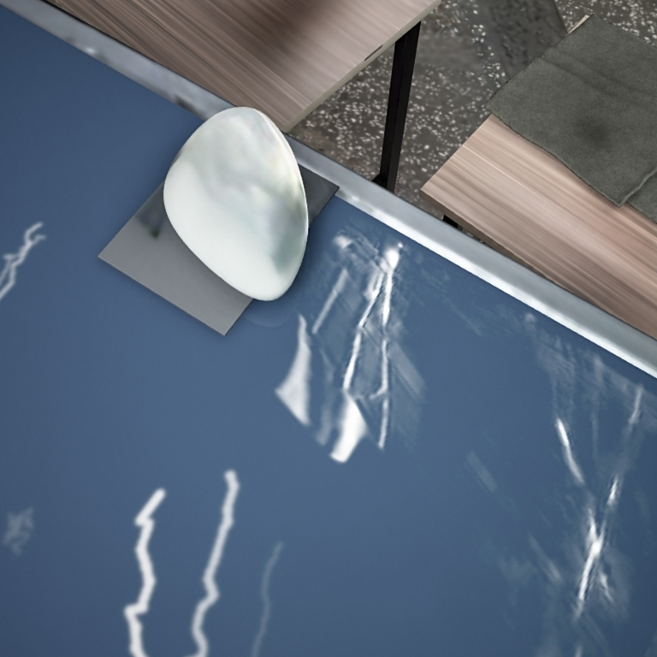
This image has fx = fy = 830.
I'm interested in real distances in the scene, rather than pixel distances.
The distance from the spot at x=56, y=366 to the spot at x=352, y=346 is 5.9 inches.
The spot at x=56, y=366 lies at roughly 16.5 inches from the camera.
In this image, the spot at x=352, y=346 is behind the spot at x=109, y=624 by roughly 2.2 inches.
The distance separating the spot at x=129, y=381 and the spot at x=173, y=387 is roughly 0.9 inches.
